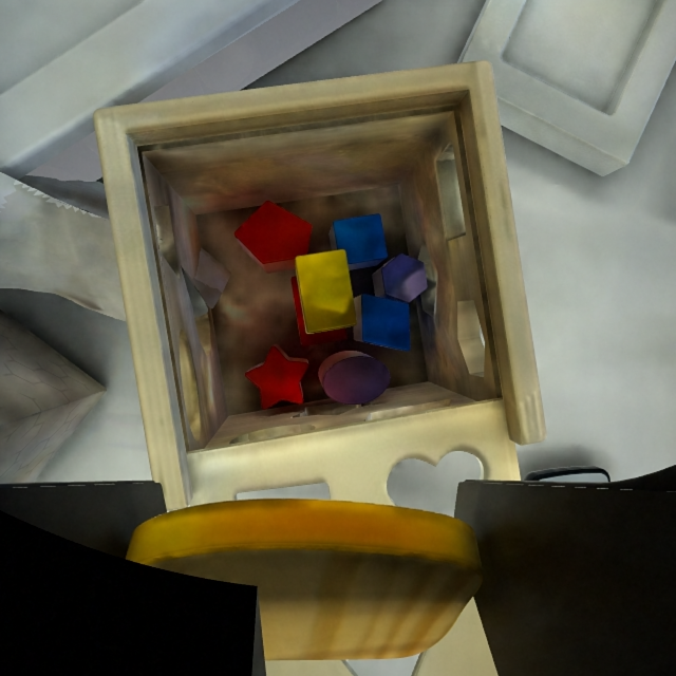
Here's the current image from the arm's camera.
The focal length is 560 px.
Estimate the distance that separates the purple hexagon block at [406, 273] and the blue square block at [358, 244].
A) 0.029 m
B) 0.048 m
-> A)
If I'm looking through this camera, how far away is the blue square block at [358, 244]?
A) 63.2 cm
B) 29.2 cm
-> B)
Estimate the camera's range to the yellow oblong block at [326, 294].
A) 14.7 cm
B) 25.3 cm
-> B)
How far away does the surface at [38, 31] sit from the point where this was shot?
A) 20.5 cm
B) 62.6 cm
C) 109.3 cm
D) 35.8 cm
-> A)
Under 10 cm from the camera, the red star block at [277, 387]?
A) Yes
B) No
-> B)
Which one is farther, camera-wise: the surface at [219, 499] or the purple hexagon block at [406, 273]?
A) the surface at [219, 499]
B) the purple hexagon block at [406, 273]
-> B)
